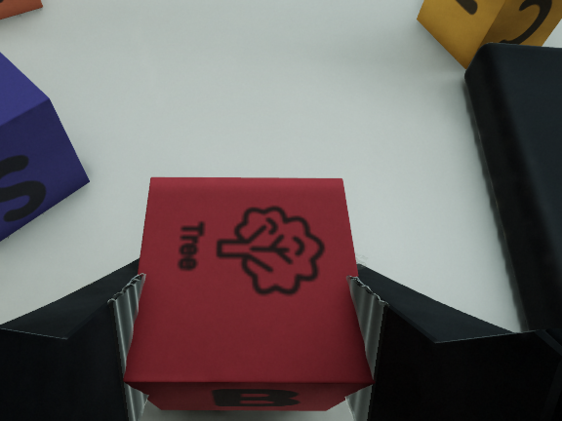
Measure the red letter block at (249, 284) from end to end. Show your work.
Real span ≈ 6.0 cm
Edges: (249, 177), (249, 410)
Apparent span = 410 - 177 = 233 px
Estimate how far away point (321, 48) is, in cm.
23.7
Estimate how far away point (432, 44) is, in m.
0.240
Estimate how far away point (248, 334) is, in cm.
8.5
